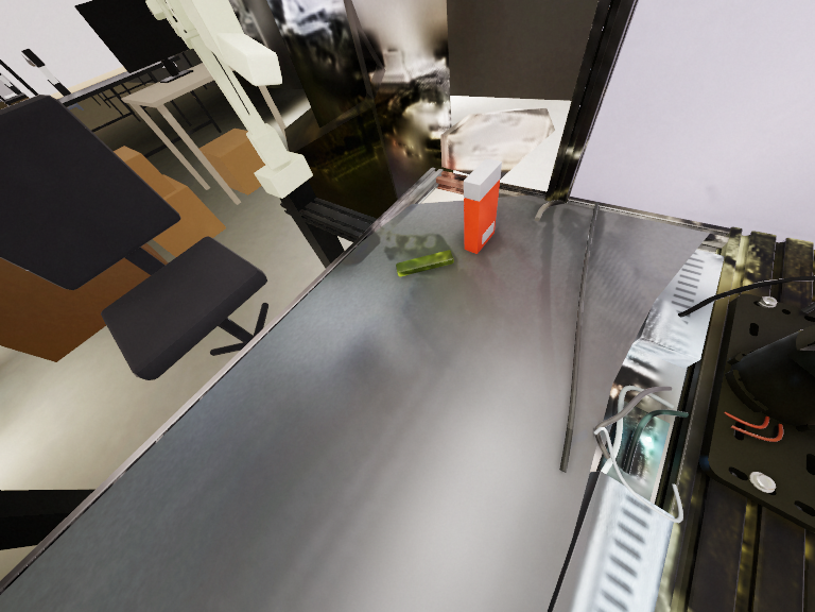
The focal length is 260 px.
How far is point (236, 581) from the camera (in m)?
0.225
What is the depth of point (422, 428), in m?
0.266
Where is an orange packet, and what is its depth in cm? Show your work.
Pixel: (486, 198)
Endpoints: (474, 252), (484, 160)
Span in pixels = sqrt((484 - 474)^2 + (252 - 160)^2) = 93 px
Physical span: about 11.8 cm
Distance from the camera = focal length * physical span / span in pixels = 260 * 11.8 / 93 = 33.0 cm
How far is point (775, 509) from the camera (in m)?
0.190
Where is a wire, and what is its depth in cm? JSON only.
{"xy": [578, 329], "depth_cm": 28.7}
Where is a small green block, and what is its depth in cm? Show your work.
Pixel: (414, 266)
Endpoints: (396, 270), (453, 256)
Span in pixels = sqrt((453 - 396)^2 + (270 - 256)^2) = 59 px
Physical span: about 8.4 cm
Distance from the camera = focal length * physical span / span in pixels = 260 * 8.4 / 59 = 37.0 cm
